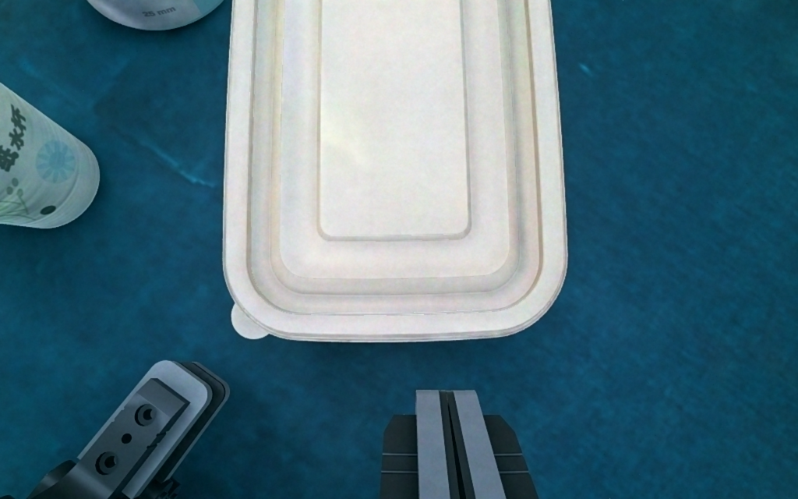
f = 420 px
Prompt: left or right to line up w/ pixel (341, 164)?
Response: left

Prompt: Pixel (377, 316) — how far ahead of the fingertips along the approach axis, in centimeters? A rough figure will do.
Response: 6 cm

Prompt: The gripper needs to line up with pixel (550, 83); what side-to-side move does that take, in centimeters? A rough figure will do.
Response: right: 5 cm

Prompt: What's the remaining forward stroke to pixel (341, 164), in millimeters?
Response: 84 mm

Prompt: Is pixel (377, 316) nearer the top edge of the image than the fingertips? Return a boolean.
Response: true

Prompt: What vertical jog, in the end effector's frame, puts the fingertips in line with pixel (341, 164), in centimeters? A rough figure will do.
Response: up: 5 cm

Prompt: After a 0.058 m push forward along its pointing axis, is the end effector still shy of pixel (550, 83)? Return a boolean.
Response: true

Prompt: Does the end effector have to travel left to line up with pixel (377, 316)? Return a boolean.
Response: true

